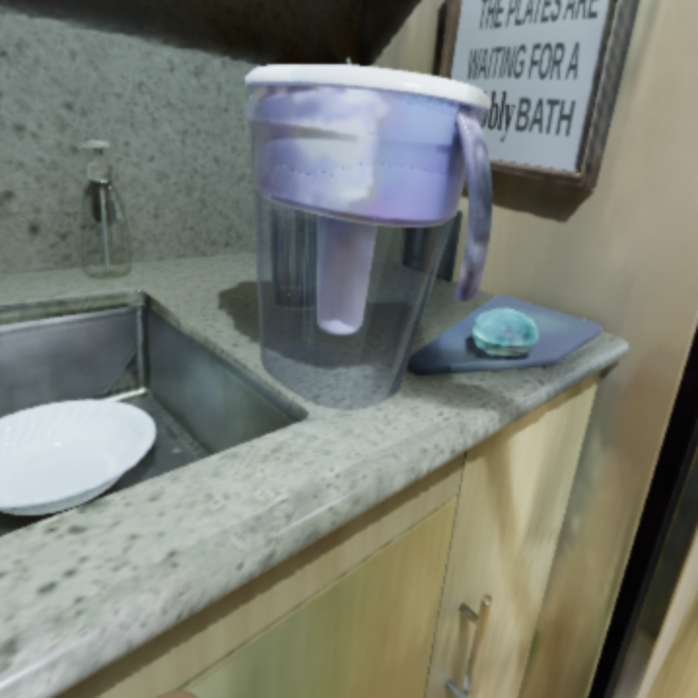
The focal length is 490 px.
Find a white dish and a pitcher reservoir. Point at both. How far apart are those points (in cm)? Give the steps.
White dish: pixel (0, 461), depth ≈ 51.6 cm
Pitcher reservoir: pixel (420, 201), depth ≈ 34.5 cm
Difference in the image plane ≈ 49.5 cm
Depth difference = 51.6 − 34.5 = 17.1 cm
Total distance = √(difference in the image plane² + depth difference²) = √(49.5² + 17.1²) = 52.4 cm
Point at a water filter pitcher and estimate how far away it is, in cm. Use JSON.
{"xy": [360, 267], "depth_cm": 36.1}
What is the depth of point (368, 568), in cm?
41.2
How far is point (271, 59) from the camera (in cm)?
82.1
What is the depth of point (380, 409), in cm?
43.0
